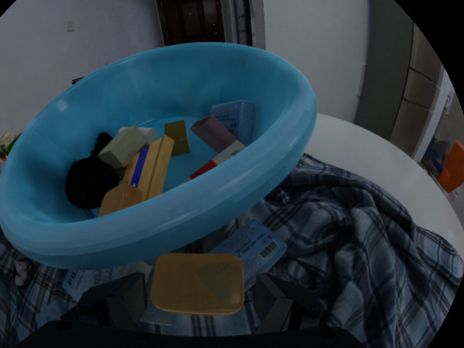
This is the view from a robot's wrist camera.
### So is the spot at pixel x=384, y=211 closer to the fingertips, or the pink pouch at x=205, y=131?
The pink pouch at x=205, y=131 is closer.

### So is the spot at pixel x=71, y=100 closer to the fingertips, or the pale green small box at x=123, y=151?
The pale green small box at x=123, y=151 is closer.

### Is the spot at pixel x=340, y=221 located on the left relative to the gripper in this image? Return a boolean.
False

### Need the vertical delta between the gripper's pointing axis and the spot at pixel x=340, y=221 in end-effector coordinates. Give it in cm.
The spot at pixel x=340, y=221 is 4.3 cm up.

### how far away is the spot at pixel x=340, y=221 from the camera in this shot
Give it in cm.
13.2 cm.

